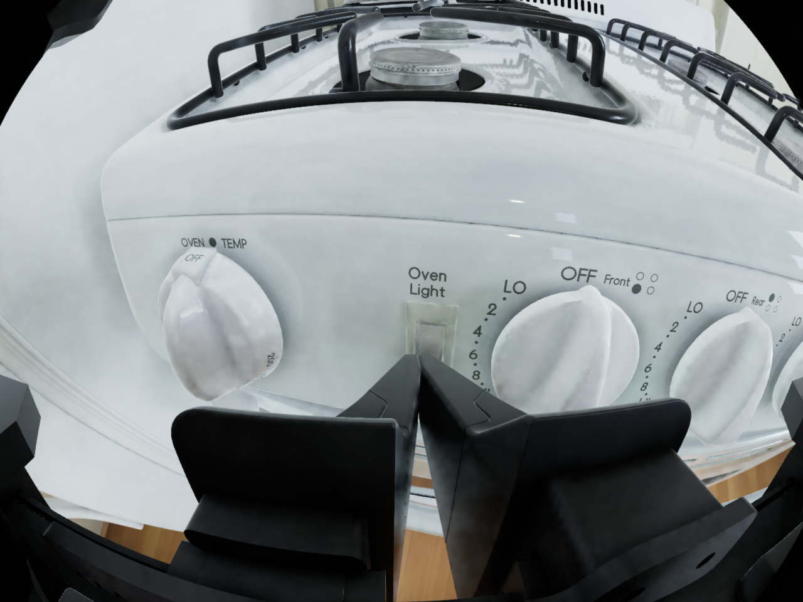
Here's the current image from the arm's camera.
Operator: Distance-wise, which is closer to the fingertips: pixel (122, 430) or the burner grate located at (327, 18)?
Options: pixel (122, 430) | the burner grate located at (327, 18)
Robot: the burner grate located at (327, 18)
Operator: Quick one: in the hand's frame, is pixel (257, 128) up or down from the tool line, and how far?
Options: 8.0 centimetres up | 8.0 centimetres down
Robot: 8.0 centimetres up
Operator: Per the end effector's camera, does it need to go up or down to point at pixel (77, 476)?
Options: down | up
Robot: down
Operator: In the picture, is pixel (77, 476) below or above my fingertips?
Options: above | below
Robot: below
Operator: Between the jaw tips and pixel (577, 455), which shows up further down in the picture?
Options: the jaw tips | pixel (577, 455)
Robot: pixel (577, 455)
